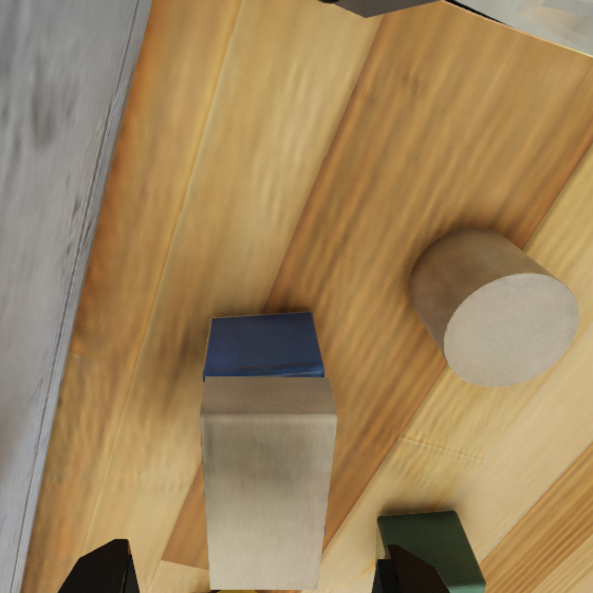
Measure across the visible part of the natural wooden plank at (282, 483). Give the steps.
True span: about 2.9 cm
Edge pixels: (204, 483), (329, 483)
Span in pixels = 329 - 204 = 125 px
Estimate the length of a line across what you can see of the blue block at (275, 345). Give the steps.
True span: about 2.8 cm
Edge pixels: (206, 350), (319, 343)
Span in pixels = sqrt((319 - 206)^2 + (350 - 343)^2) = 113 px
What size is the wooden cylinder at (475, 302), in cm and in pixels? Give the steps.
True span: about 4.1 cm
Edge pixels: (418, 257), (554, 363)
Span in pixels = sqrt((554 - 418)^2 + (363 - 257)^2) = 172 px
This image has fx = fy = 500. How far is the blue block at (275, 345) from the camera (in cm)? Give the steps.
Depth = focal length * true span / span in pixels = 500 * 2.8 / 113 = 12.4 cm
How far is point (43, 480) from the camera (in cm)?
17.5
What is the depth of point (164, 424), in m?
0.163
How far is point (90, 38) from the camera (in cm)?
7.4
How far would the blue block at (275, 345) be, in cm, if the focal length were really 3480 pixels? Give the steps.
Depth = focal length * true span / span in pixels = 3480 * 2.8 / 113 = 86.2 cm
